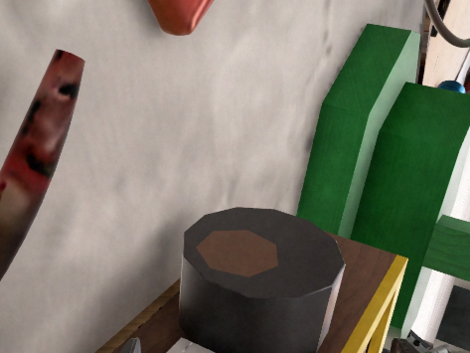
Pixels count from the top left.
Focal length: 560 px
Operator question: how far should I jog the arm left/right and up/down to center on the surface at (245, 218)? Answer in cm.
0.3 to the left and 0.6 up
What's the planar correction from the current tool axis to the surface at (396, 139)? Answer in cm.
7.8 to the right and 1.0 down
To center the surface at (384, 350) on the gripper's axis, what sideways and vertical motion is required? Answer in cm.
12.3 to the right and 22.1 down
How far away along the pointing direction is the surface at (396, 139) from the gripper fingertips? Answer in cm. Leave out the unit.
16.6
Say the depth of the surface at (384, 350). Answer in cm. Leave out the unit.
45.7
